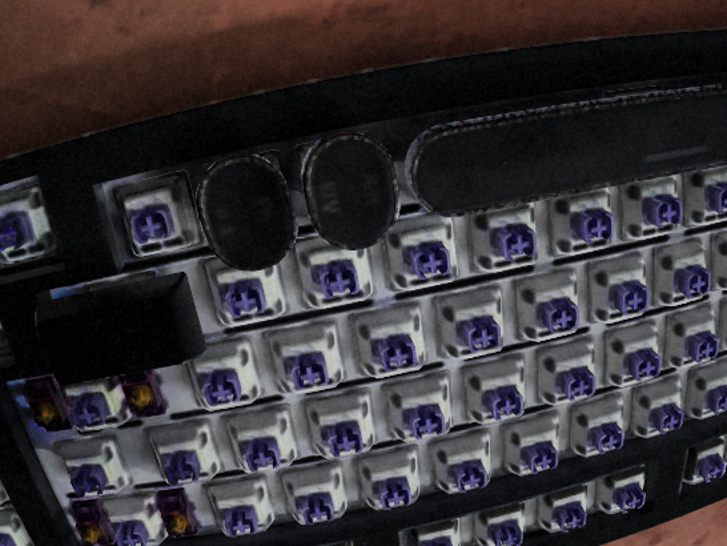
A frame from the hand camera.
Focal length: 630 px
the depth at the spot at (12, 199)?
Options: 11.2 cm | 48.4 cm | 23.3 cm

11.2 cm

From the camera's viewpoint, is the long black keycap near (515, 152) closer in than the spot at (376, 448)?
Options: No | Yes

Yes

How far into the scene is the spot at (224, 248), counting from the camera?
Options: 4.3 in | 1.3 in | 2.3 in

4.3 in

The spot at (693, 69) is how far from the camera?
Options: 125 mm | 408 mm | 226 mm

125 mm

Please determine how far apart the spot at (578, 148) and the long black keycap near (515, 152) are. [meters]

0.013 m

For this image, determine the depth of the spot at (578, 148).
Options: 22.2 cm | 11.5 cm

11.5 cm

